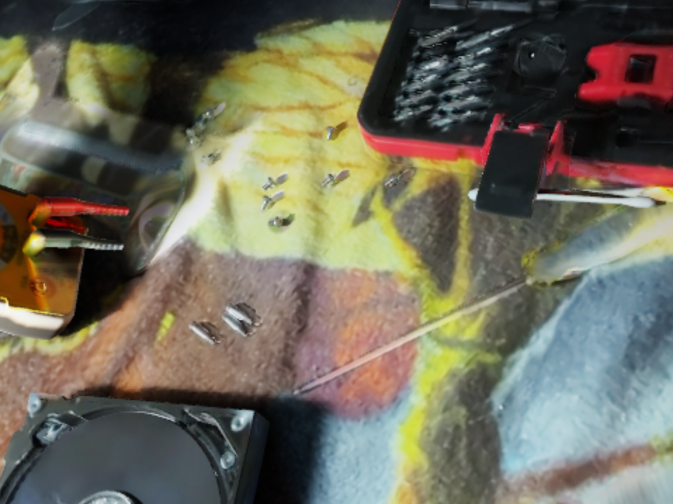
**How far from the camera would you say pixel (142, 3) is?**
Pixel (142, 3) lies at roughly 43.3 cm from the camera.

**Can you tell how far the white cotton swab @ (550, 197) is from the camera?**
The white cotton swab @ (550, 197) lies at roughly 29.6 cm from the camera.

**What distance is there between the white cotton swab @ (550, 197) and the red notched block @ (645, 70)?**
From the white cotton swab @ (550, 197) to the red notched block @ (645, 70) it is 6.5 cm.

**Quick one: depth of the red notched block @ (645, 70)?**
The red notched block @ (645, 70) is at a depth of 28.9 cm.

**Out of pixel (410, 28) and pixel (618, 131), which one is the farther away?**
Between pixel (410, 28) and pixel (618, 131), the greater distance from the camera belongs to pixel (410, 28).

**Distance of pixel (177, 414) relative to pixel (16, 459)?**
The distance from pixel (16, 459) to pixel (177, 414) is 6.9 cm.

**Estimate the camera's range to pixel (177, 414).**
The picture puts pixel (177, 414) at a depth of 27.7 cm.

